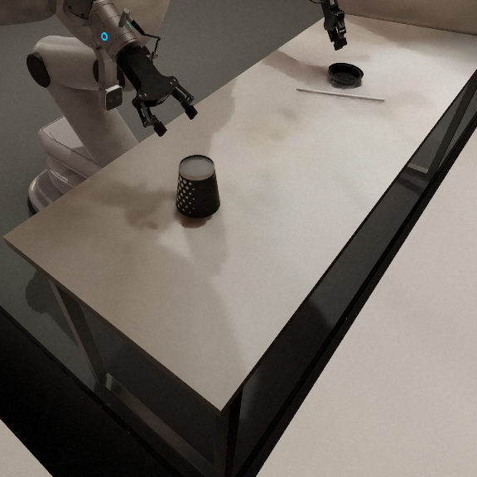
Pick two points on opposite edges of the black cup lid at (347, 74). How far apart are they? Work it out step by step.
True size ≈ 9.0 cm
Edge pixels: (329, 74), (363, 74)
Size in the image = 363 - 329 = 34 px
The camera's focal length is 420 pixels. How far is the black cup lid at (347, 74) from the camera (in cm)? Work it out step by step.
Distance = focal length * true size / size in the image = 420 * 9.0 / 34 = 111.2 cm
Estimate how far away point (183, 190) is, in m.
0.760
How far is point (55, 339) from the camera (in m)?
1.372
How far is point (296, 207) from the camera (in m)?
0.801
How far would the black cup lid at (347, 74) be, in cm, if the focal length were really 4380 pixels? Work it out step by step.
Distance = focal length * true size / size in the image = 4380 * 9.0 / 34 = 1159.4 cm
